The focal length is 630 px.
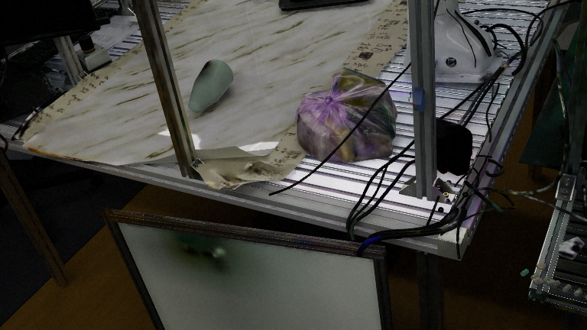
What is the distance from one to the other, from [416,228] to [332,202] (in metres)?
0.176

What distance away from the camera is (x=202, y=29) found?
1873 mm

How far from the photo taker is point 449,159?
1159 millimetres

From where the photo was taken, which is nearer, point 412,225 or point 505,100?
point 412,225

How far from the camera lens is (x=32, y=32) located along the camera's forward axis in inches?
60.84

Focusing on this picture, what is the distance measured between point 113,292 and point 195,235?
38.33 inches

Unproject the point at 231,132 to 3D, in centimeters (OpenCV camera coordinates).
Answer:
(-13.7, -7.2, 140.2)

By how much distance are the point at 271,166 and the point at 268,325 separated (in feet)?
1.215

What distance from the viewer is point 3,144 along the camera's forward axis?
158.1cm

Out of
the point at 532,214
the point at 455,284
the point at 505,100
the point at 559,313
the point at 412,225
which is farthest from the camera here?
the point at 532,214

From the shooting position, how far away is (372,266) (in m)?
1.146

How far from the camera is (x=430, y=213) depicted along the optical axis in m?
1.080

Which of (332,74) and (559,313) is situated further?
(559,313)

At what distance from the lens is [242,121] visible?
4.693ft

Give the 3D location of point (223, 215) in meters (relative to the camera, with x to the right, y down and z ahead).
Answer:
(-0.260, 0.186, 2.336)

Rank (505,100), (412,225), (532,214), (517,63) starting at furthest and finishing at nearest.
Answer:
(532,214) → (517,63) → (505,100) → (412,225)

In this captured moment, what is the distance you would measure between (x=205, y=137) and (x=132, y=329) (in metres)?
0.865

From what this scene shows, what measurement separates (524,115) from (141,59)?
1.557m

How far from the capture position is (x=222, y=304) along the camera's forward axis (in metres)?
1.393

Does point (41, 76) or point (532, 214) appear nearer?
point (41, 76)

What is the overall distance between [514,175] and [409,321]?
2.466 ft

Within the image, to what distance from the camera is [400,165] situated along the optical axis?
122.0 centimetres

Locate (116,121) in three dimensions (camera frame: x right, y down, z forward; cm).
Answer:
(-42.8, -10.6, 152.2)
